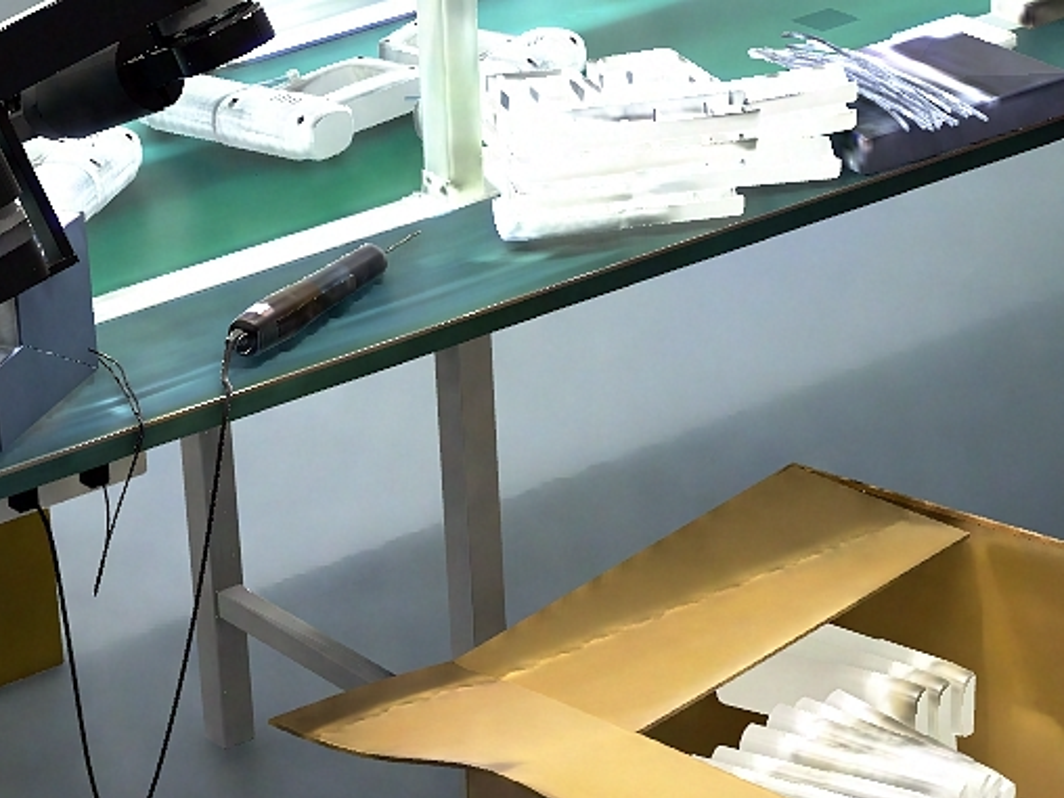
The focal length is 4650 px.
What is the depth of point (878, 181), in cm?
423.5
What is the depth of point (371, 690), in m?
4.115
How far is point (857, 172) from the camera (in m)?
4.243
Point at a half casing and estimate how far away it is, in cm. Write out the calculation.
Location: (721, 116)
Edges: (511, 115), (745, 94)
Size in pixels = √((745 − 511)² + (115 − 94)²) = 235 px
True size ≈ 21.4 cm
Distance from the camera = focal length × true size / size in pixels = 4650 × 21.4 / 235 = 423.4 cm
